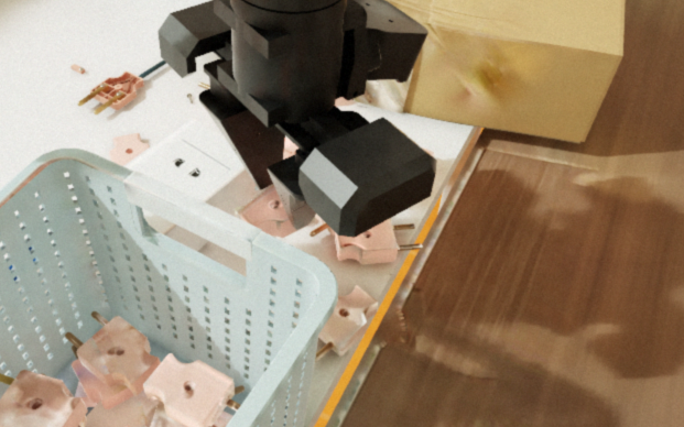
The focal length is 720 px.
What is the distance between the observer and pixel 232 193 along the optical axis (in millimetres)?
517

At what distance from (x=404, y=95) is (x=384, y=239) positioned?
15.5cm

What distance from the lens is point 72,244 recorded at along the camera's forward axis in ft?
1.37

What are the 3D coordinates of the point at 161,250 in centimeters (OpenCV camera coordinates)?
(-9.9, 2.0, 39.4)

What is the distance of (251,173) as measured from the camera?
1.449 ft

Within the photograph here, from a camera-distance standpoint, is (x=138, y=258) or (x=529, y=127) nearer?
(x=138, y=258)

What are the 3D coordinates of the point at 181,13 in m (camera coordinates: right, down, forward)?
(-0.094, -0.117, 0.421)

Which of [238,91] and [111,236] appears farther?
[111,236]

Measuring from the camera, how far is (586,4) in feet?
1.93

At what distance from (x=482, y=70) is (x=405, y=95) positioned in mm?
69

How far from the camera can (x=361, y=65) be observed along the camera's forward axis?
373 millimetres

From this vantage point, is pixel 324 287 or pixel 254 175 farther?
pixel 254 175

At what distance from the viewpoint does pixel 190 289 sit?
0.41 m

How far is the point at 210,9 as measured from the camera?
1.399ft

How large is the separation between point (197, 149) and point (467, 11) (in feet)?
0.79

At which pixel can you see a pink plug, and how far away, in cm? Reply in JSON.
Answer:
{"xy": [186, 401], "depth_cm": 38.2}

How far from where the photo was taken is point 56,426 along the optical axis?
355 mm

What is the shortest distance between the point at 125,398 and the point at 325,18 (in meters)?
0.24
